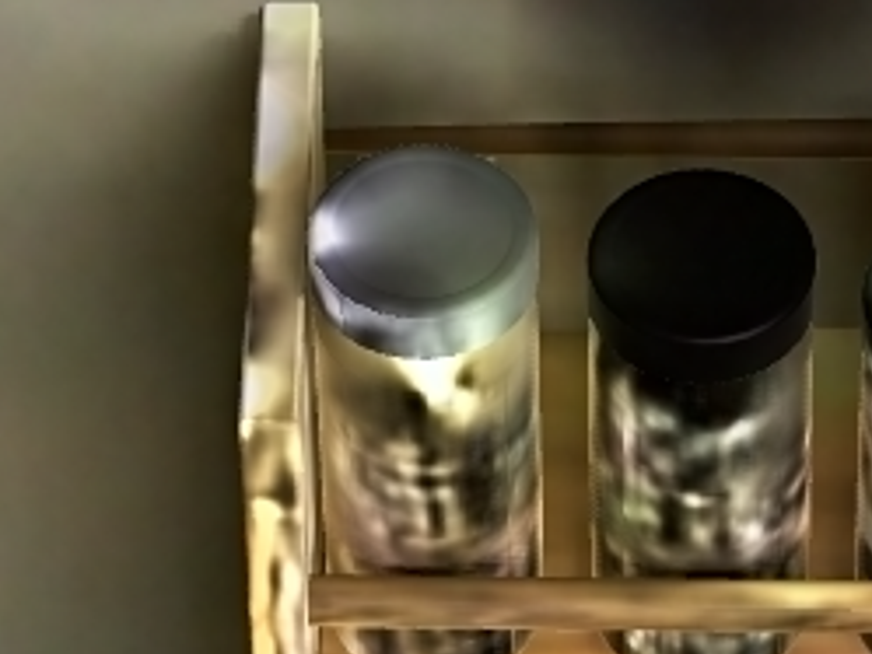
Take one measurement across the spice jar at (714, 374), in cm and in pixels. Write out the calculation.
Actual size ≈ 4.2 cm
Edges: (589, 374), (812, 374)
Apparent size = 812 - 589 = 223 px
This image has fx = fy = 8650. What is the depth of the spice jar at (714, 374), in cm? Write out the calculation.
Depth = focal length × actual size / apparent size = 8650 × 4.2 / 223 = 162.9 cm
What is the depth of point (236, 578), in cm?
179.5
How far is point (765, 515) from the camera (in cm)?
163.3
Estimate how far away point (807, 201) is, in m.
1.700
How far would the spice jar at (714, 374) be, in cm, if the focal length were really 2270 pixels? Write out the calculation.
Depth = focal length × actual size / apparent size = 2270 × 4.2 / 223 = 42.8 cm
